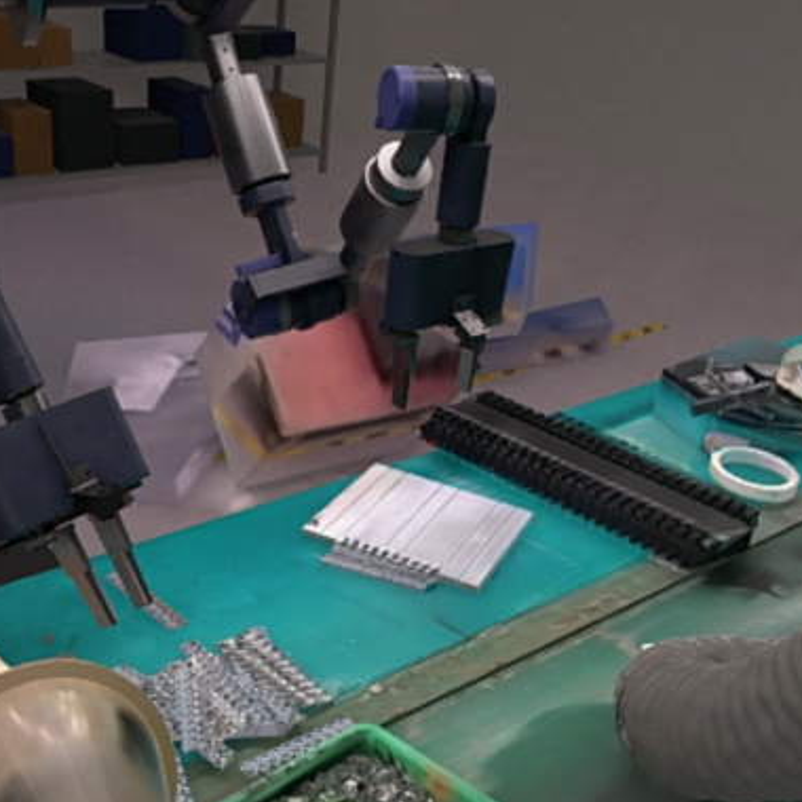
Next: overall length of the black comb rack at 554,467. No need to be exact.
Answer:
~39 centimetres
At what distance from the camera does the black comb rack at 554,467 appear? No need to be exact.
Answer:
~131 centimetres
